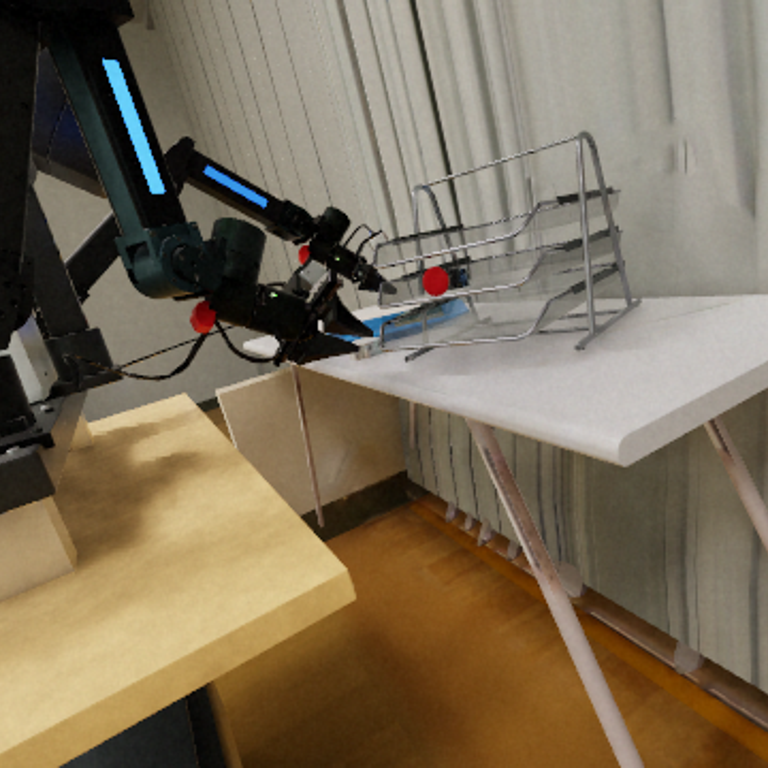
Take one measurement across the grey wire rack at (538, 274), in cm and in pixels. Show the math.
Actual size ≈ 32.7 cm
Edge pixels: (401, 276), (620, 233)
Size in the image = √((620 − 401)² + (276 − 233)²) = 223 px
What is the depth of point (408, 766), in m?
0.967
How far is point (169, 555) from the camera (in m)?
0.436
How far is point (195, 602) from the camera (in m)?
0.361
